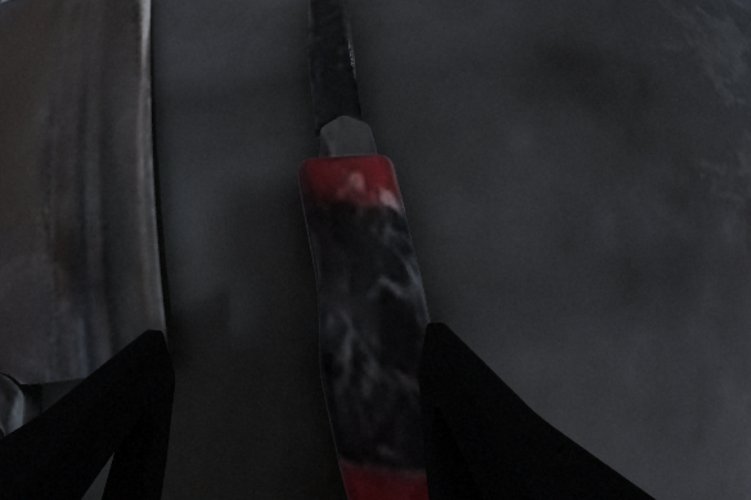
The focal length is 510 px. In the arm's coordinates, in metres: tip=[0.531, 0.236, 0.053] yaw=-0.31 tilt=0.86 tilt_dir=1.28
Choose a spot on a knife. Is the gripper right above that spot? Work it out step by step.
Knife: pixel (363, 184)
Going straight down, the gripper lands at: (313, 365)
Offset right in the picture ≈ 0.017 m
Offset up in the picture ≈ 0.060 m
Picture right, in the arm's axes = (cos(yaw), sin(yaw)) = (cos(-0.31), sin(-0.31)) = (0.952, -0.305)
Picture up, in the arm's axes = (-sin(yaw), cos(yaw)) = (0.305, 0.952)
Move = offset right × picture right + offset up × picture up = 0.017 × (0.952, -0.305) + 0.060 × (0.305, 0.952) = (0.034, 0.052) m
Target = tip + move = (0.531, 0.236) + (0.034, 0.052) = (0.565, 0.288) m
Distance to move = √(0.034² + 0.052²) = 0.062 m
Lined up (within 0.02 m)? 0.062 ≥ 0.02, so no
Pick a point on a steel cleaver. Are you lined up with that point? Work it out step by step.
Steel cleaver: pixel (28, 311)
Going straight down, the gripper lands at: (313, 365)
Offset right in the picture ≈ -0.109 m
Offset up in the picture ≈ 0.016 m
Picture right, in the arm's axes = (cos(yaw), sin(yaw)) = (cos(-0.31), sin(-0.31)) = (0.952, -0.305)
Picture up, in the arm's axes = (-sin(yaw), cos(yaw)) = (0.305, 0.952)
Move = offset right × picture right + offset up × picture up = -0.109 × (0.952, -0.305) + 0.016 × (0.305, 0.952) = (-0.099, 0.048) m
Target = tip + move = (0.531, 0.236) + (-0.099, 0.048) = (0.432, 0.284) m
Distance to move = √((-0.099)² + 0.048²) = 0.110 m
Lined up (within 0.02 m)? 0.110 ≥ 0.02, so no
